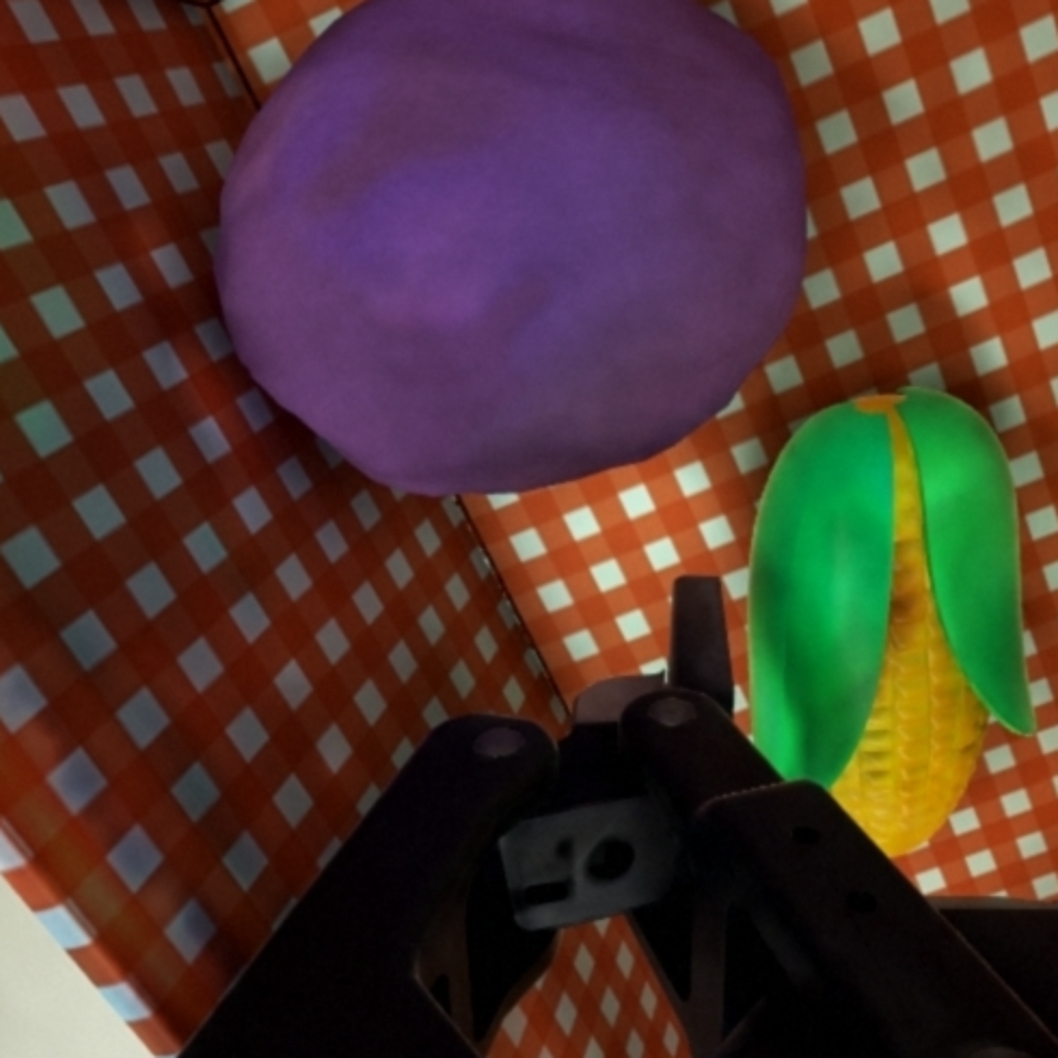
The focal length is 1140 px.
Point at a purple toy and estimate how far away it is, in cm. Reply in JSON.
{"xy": [603, 191], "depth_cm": 12.6}
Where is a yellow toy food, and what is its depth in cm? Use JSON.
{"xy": [894, 663], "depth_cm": 17.0}
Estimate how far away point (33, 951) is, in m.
0.239
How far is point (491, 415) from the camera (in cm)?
13.4
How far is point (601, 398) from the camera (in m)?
0.135
